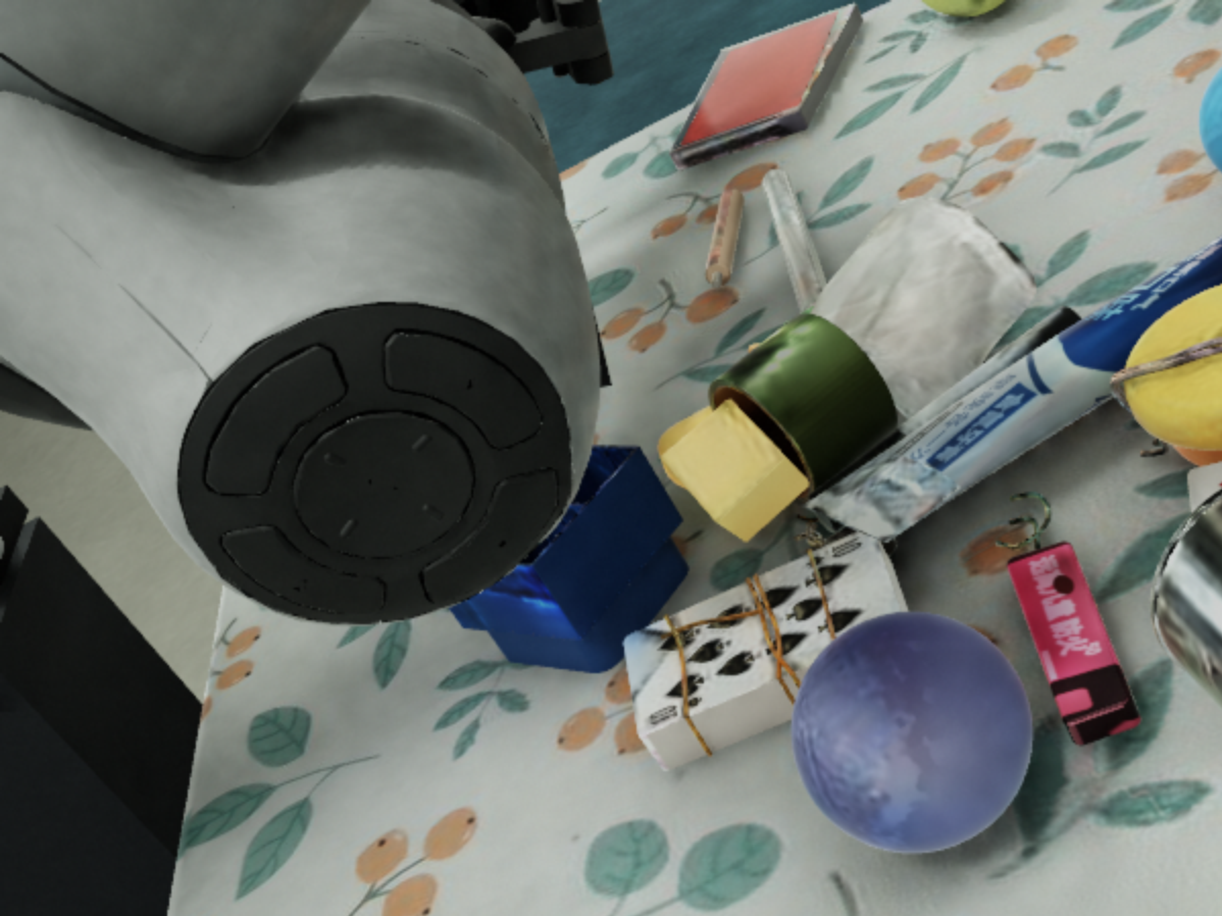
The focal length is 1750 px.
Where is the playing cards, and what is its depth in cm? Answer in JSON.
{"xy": [766, 641], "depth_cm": 56.3}
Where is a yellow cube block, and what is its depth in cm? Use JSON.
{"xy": [715, 460], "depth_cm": 62.0}
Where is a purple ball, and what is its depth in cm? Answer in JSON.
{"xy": [927, 694], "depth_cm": 44.9}
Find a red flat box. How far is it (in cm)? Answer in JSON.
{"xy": [749, 94], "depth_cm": 95.3}
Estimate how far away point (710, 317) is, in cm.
79.8
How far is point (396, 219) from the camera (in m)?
0.31
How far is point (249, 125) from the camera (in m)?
0.33
